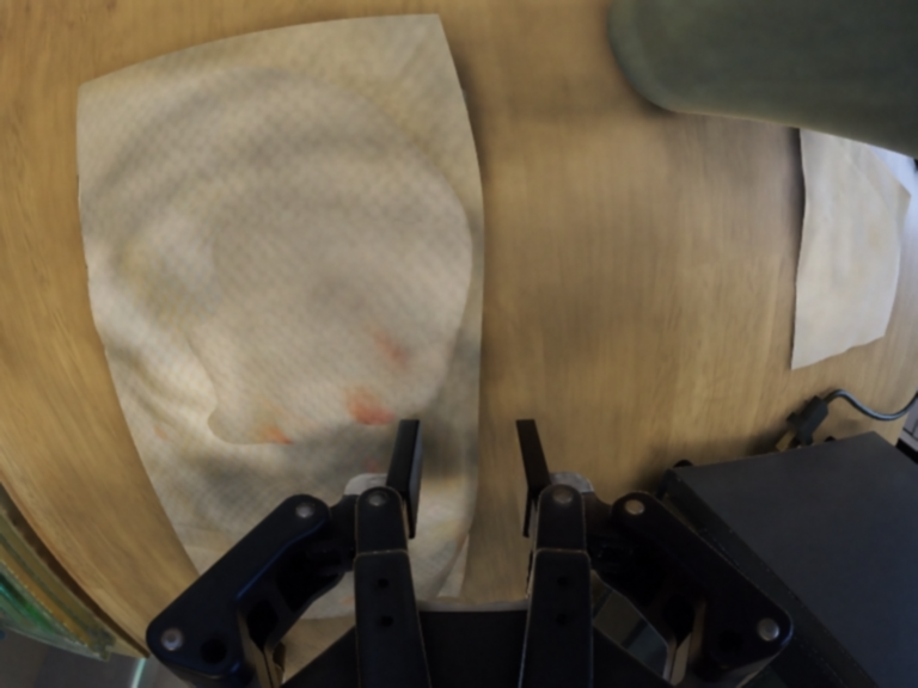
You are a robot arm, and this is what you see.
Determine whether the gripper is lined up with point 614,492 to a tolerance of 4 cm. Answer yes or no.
no
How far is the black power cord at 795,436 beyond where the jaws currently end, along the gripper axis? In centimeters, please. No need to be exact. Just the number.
3
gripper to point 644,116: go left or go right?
right
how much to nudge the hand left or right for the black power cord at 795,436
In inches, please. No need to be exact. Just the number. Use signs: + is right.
+8
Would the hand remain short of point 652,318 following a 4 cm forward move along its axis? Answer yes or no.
no
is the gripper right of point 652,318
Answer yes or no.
no
